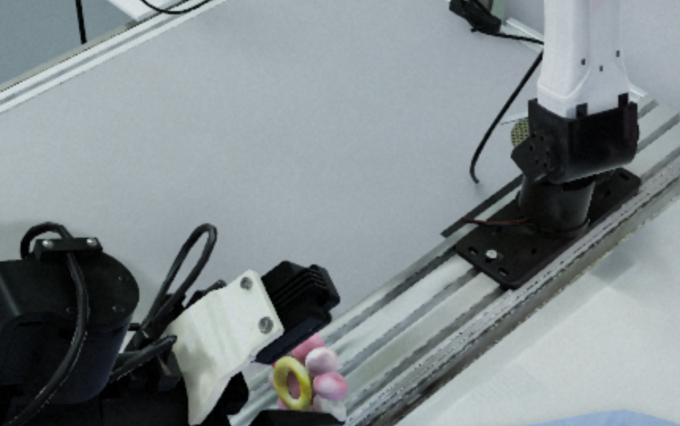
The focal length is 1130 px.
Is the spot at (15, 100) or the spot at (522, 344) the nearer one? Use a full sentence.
Of the two, the spot at (15, 100) and the spot at (522, 344), the one nearest the camera is the spot at (522, 344).
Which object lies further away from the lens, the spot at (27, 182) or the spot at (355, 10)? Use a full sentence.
Depth comparison of the spot at (27, 182) and the spot at (355, 10): the farther is the spot at (355, 10).
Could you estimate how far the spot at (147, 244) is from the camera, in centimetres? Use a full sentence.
The spot at (147, 244) is at a depth of 103.5 cm.
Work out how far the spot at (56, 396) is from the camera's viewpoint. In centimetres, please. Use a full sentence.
The scene depth at the spot at (56, 396) is 51.8 cm.
